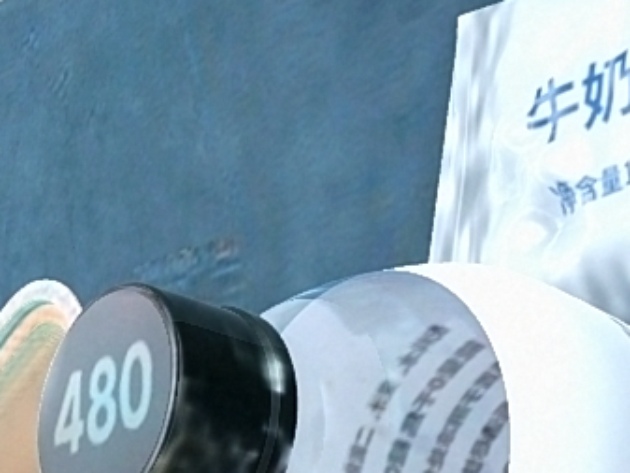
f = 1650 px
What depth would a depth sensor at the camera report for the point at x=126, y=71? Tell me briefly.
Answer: Depth: 63.3 cm.
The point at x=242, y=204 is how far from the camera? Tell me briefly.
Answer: 55.2 cm.
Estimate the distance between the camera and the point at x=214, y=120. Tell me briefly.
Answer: Maybe 57.8 cm.
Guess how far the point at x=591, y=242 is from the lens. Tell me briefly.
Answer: That's 38.7 cm.
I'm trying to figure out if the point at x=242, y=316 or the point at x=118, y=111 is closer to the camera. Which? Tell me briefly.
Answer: Looks like the point at x=242, y=316.
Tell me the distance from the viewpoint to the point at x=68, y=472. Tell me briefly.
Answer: Around 19.8 cm.
